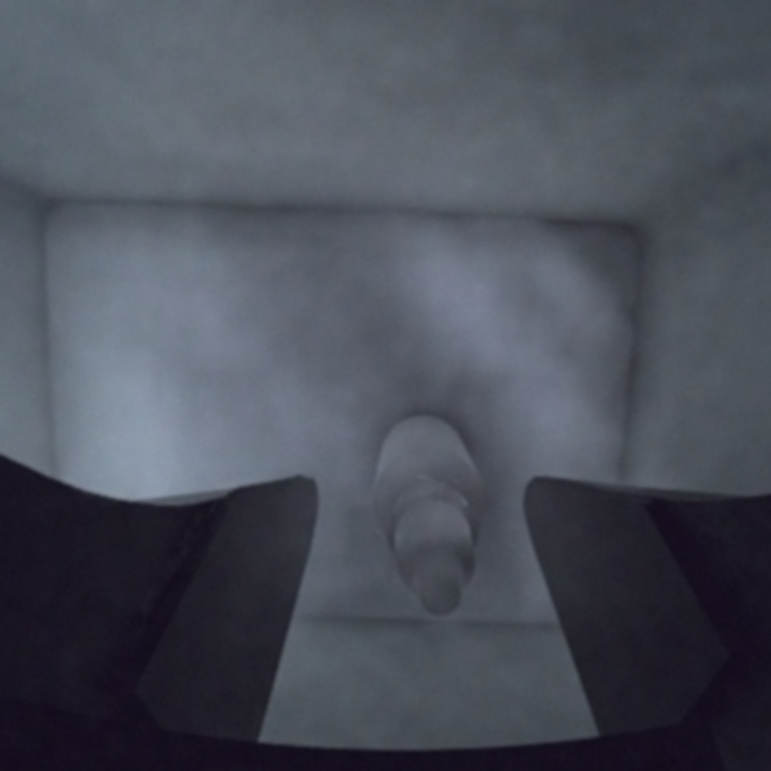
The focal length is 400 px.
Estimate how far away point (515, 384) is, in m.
0.148
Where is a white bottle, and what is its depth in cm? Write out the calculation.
Position in the image: (411, 444)
Edges: (374, 484), (475, 471)
Span in pixels = sqrt((475 - 374)^2 + (484 - 471)^2) = 102 px
Real span: about 2.6 cm
Distance = focal length * real span / span in pixels = 400 * 2.6 / 102 = 10.2 cm
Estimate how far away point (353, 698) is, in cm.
12.6
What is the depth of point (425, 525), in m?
0.080
